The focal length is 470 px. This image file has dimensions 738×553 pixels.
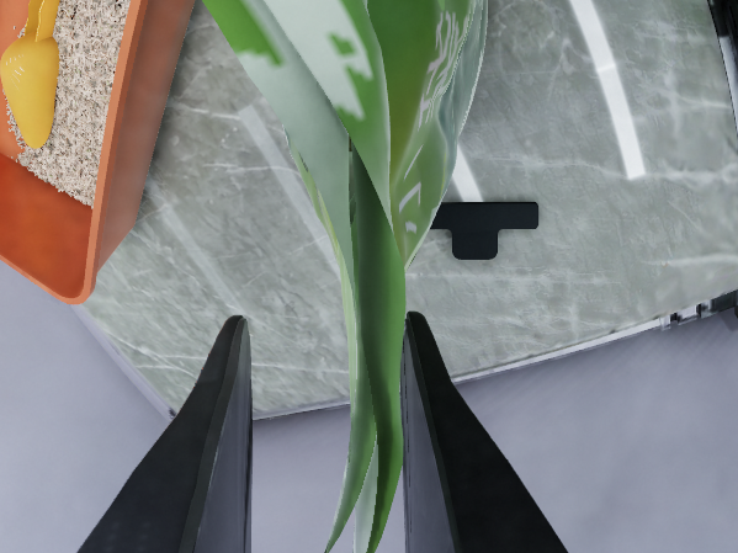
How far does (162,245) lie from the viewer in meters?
0.438

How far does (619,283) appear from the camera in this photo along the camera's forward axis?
1.223 feet

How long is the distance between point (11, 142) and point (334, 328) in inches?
16.06

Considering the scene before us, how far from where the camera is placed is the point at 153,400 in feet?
2.056

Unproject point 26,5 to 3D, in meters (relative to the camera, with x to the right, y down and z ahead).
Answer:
(-0.313, -0.253, 0.300)

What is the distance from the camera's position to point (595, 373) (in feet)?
1.439

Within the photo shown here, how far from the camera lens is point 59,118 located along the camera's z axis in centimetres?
35.4

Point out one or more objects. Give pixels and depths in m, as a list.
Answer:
- yellow litter scoop [30,57]: 0.290 m
- black t-shaped slab [486,221]: 0.353 m

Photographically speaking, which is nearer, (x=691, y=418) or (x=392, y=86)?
(x=392, y=86)

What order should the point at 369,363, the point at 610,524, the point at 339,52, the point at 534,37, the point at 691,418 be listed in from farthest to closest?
the point at 691,418 > the point at 610,524 > the point at 534,37 > the point at 369,363 > the point at 339,52

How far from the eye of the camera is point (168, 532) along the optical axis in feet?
0.232

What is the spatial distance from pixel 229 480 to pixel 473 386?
45.5 centimetres

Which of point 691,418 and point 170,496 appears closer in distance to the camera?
point 170,496

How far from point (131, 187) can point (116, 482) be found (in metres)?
0.424

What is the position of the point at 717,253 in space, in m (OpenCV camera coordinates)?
(0.309, -0.019, 0.336)

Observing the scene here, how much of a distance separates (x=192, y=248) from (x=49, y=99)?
0.202 metres

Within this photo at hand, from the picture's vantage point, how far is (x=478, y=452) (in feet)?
0.294

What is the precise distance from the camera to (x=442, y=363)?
0.356ft
